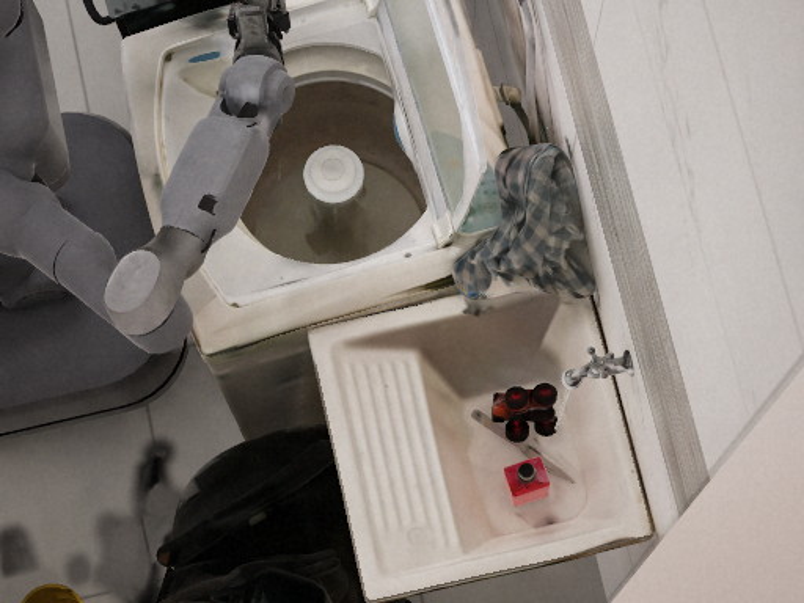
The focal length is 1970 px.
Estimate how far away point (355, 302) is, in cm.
306.7
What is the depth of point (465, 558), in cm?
301.2
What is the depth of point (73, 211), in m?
3.760
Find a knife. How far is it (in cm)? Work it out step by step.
Position in the image: (486, 421)
Endpoints: (472, 411), (576, 483)
Apparent span = √((576 − 472)² + (483 − 411)²) = 126 px
Actual span ≈ 20.9 cm
Depth = focal length × actual span ÷ apparent span = 1970 × 20.9 ÷ 126 = 326.8 cm
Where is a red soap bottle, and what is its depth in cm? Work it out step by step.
Position in the image: (531, 493)
Endpoints: (507, 488), (547, 475)
Apparent span = √((547 − 507)² + (488 − 475)²) = 42 px
Actual span ≈ 6.8 cm
Depth = focal length × actual span ÷ apparent span = 1970 × 6.8 ÷ 42 = 319.0 cm
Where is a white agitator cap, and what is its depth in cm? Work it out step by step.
Position in the image: (324, 176)
Endpoints: (303, 174), (363, 174)
Apparent span = 363 − 303 = 60 px
Actual span ≈ 10.0 cm
Depth = focal length × actual span ÷ apparent span = 1970 × 10.0 ÷ 60 = 328.3 cm
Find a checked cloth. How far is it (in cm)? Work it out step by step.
Position in the image: (536, 236)
Endpoints: (521, 146), (523, 291)
Apparent span = √((523 − 521)² + (291 − 146)²) = 145 px
Actual span ≈ 22.3 cm
Depth = focal length × actual span ÷ apparent span = 1970 × 22.3 ÷ 145 = 303.0 cm
